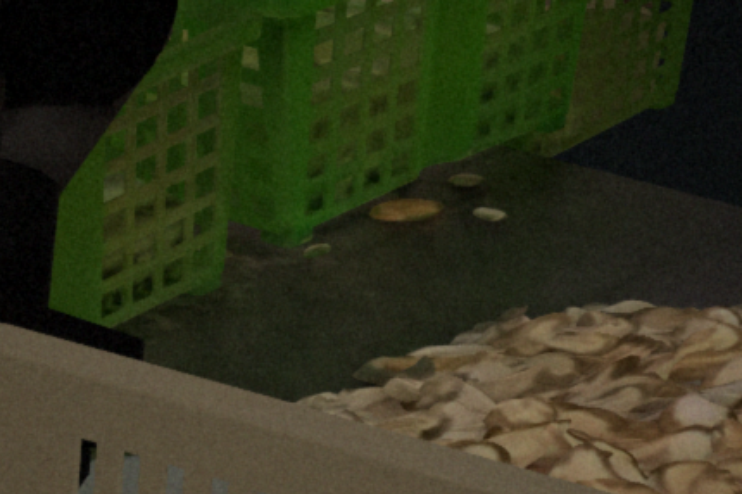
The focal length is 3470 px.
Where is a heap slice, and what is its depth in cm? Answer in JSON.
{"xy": [427, 399], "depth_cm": 115.1}
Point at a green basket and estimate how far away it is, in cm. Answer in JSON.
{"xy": [287, 59], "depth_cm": 126.9}
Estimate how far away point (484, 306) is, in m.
1.27
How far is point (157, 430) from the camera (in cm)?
74.5
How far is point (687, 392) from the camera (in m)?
1.15
